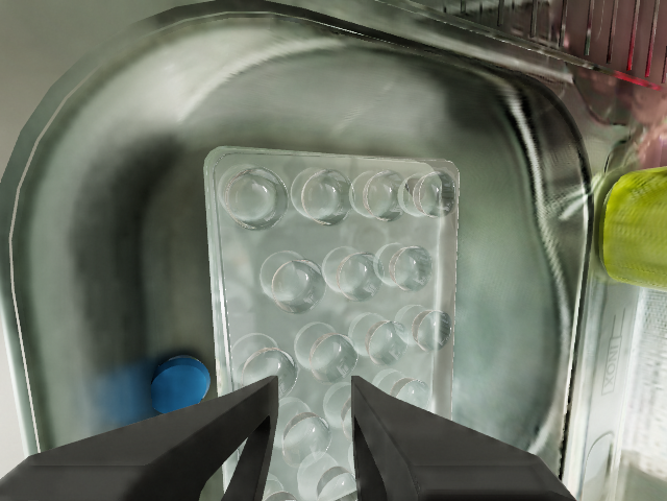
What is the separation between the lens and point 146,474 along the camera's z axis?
38mm

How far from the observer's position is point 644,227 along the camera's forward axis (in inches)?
8.20

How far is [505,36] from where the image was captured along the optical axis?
153 millimetres

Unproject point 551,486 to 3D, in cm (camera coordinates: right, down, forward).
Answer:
(2.6, 2.8, 3.6)

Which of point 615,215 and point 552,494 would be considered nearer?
point 552,494

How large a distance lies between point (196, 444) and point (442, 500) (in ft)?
0.125

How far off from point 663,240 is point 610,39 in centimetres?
13.3

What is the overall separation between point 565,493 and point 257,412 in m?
0.069

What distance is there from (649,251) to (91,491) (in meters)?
0.300

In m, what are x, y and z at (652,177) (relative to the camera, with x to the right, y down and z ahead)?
(0.220, -0.050, 0.211)

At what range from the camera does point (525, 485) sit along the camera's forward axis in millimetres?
36

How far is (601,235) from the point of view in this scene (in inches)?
9.14

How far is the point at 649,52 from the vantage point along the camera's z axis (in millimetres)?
211

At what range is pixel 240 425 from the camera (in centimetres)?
7.0

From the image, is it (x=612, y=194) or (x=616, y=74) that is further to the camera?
(x=612, y=194)

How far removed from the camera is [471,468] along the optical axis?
0.125ft

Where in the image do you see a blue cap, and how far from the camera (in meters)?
(168,390), 0.232 meters

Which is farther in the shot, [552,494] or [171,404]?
[171,404]
